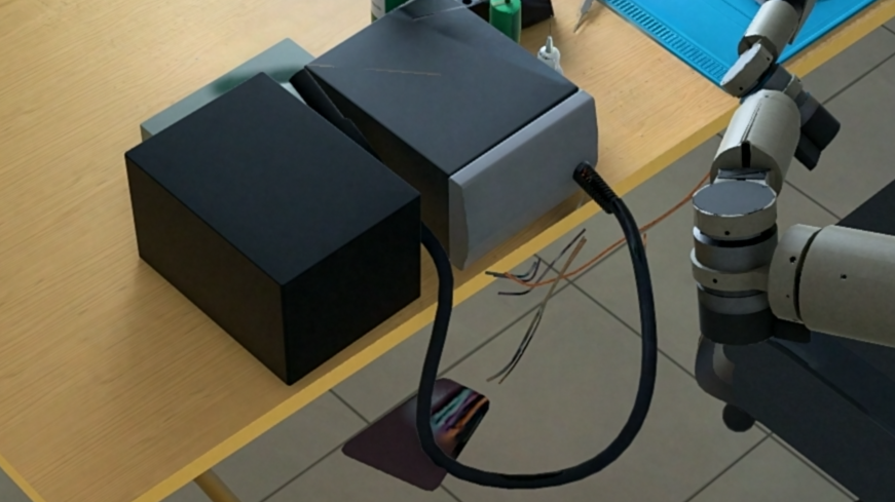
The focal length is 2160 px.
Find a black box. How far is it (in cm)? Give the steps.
Location: (285, 255)
Opposite edges: (167, 127), (387, 319)
Apparent size = √((387 − 167)² + (319 − 127)²) = 292 px
Physical size ≈ 29.1 cm
Distance = focal length × physical size / apparent size = 2160 × 29.1 / 292 = 215.3 cm
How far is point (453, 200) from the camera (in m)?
2.176
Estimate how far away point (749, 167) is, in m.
2.053
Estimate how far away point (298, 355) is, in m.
2.120
